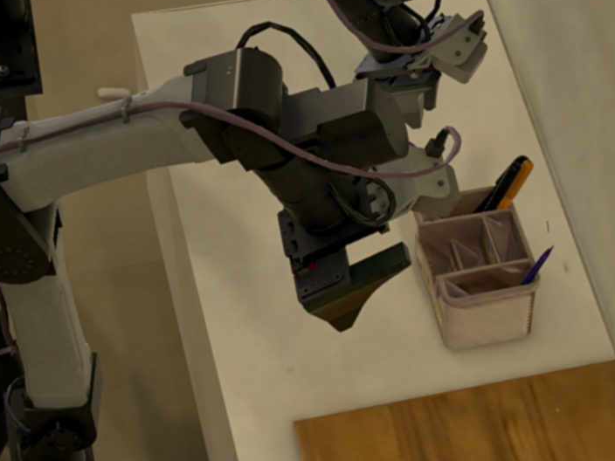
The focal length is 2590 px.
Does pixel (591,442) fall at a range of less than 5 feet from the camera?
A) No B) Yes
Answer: A
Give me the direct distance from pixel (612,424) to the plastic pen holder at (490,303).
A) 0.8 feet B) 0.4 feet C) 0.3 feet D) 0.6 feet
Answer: D
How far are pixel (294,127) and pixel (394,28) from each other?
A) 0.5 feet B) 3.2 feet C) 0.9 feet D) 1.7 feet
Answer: D
